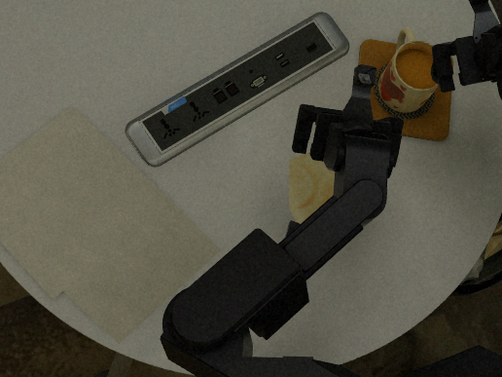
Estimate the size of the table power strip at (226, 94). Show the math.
Actual span ≈ 38.1 cm
Opposite edges: (135, 149), (339, 27)
Span in the image = √((339 − 135)² + (149 − 27)²) = 238 px
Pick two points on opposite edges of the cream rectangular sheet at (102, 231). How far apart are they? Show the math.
Actual span ≈ 30.1 cm
Opposite edges: (21, 153), (169, 297)
Span in the image = √((169 − 21)² + (297 − 153)²) = 206 px
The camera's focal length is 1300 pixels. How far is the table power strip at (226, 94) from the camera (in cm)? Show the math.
Depth = focal length × actual span / span in the image = 1300 × 38.1 / 238 = 208.1 cm
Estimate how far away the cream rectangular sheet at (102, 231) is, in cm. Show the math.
Depth = focal length × actual span / span in the image = 1300 × 30.1 / 206 = 190.0 cm
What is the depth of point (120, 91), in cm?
195.6
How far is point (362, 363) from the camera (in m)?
2.673
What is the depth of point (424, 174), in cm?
201.6
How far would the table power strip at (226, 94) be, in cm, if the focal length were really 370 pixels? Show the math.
Depth = focal length × actual span / span in the image = 370 × 38.1 / 238 = 59.2 cm
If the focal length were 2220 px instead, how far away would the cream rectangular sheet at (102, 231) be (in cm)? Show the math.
Depth = focal length × actual span / span in the image = 2220 × 30.1 / 206 = 324.4 cm
